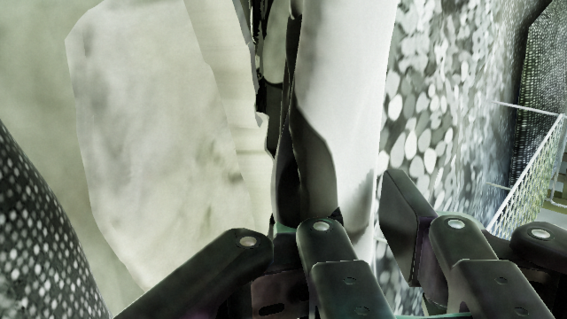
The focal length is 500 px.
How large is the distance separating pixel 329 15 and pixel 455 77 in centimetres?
90.2

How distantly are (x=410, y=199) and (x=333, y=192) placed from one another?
0.03m

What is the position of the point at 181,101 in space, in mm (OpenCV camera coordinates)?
(-62, -35, 307)

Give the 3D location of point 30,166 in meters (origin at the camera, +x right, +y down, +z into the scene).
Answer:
(-0.148, 0.004, 0.295)

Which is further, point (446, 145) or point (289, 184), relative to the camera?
point (446, 145)

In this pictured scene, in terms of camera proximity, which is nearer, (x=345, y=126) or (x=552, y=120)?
(x=345, y=126)

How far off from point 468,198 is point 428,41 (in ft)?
1.72

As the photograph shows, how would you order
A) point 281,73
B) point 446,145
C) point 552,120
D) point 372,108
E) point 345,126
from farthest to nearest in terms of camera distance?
1. point 552,120
2. point 446,145
3. point 281,73
4. point 372,108
5. point 345,126

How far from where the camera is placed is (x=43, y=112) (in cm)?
37.4

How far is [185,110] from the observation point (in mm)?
312

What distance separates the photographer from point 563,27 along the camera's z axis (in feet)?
4.21

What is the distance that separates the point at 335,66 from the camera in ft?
0.40

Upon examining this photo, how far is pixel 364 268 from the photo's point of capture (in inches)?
3.87

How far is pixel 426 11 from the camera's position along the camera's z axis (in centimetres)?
78.8

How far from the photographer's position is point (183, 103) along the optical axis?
309 millimetres

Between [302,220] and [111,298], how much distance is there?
1.276 ft

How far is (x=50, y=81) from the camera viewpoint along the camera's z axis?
37.3cm
